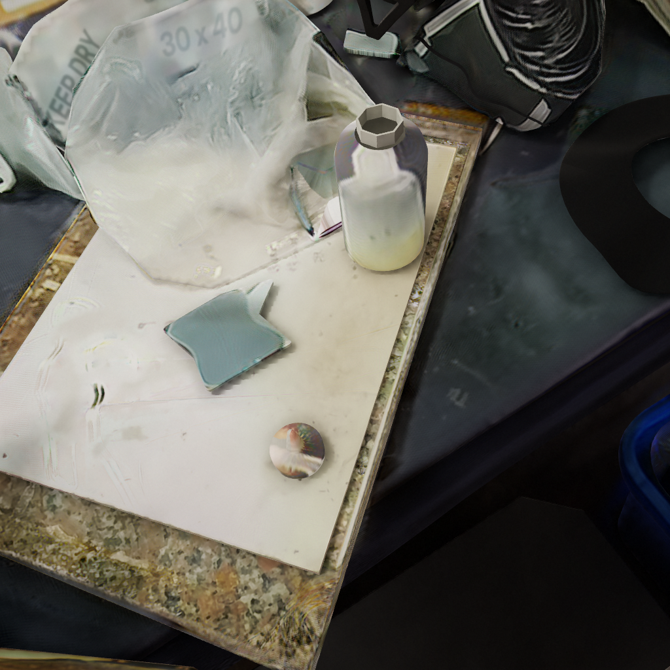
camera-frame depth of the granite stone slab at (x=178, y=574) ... 41.2 cm
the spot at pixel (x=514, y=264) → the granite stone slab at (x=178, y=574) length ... 35.5 cm
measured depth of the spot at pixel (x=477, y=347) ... 50.0 cm
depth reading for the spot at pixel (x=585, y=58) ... 57.2 cm
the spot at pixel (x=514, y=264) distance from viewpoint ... 53.9 cm
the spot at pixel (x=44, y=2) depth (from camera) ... 79.2 cm
